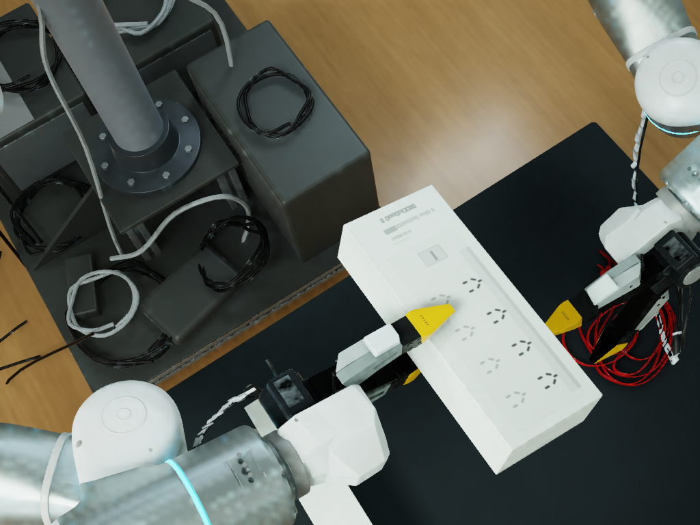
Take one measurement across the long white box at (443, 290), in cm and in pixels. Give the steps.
True size: about 28.5 cm
Opposite edges: (382, 206), (552, 439)
Size in pixels = sqrt((552 - 382)^2 + (439 - 206)^2) = 288 px
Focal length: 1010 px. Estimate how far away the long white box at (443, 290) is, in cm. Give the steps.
Distance = focal length * true size / size in pixels = 1010 * 28.5 / 288 = 99.9 cm
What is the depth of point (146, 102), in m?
1.927
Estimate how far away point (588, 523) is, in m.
1.300
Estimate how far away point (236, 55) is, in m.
2.057
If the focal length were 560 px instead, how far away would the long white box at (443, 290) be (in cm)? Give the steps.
Distance = focal length * true size / size in pixels = 560 * 28.5 / 288 = 55.4 cm
